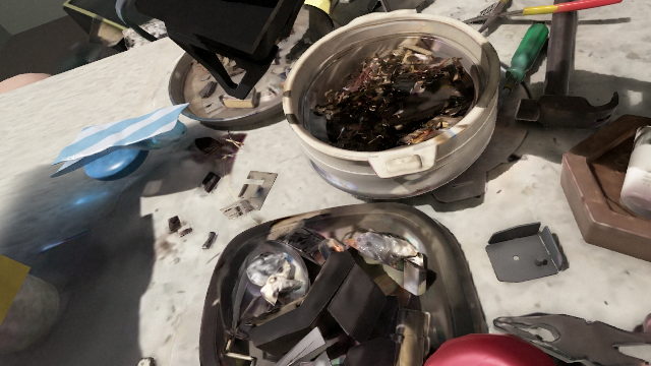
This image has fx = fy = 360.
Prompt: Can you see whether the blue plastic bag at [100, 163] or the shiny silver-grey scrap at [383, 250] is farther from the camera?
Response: the blue plastic bag

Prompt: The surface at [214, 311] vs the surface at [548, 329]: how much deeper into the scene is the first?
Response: approx. 0.040 m

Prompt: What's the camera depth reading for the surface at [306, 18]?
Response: approx. 0.534 m

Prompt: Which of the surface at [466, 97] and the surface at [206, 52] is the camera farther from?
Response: the surface at [466, 97]

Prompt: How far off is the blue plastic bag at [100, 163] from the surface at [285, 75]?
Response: approx. 0.253 m

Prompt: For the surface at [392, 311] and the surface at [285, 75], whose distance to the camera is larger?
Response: the surface at [285, 75]

